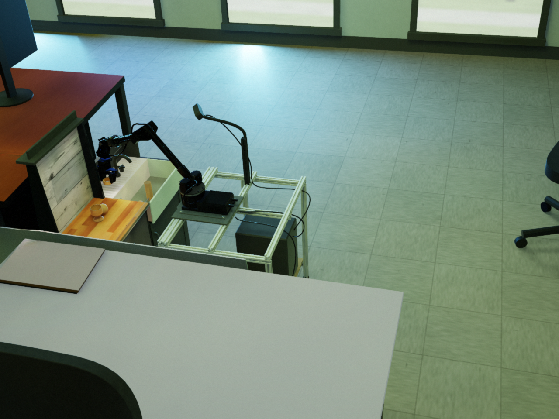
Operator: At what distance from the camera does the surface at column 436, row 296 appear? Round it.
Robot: Approx. 3.0 meters
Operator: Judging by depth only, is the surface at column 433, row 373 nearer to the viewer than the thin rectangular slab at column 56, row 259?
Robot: Nope
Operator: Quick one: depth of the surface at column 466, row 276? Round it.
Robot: Approx. 3.1 meters
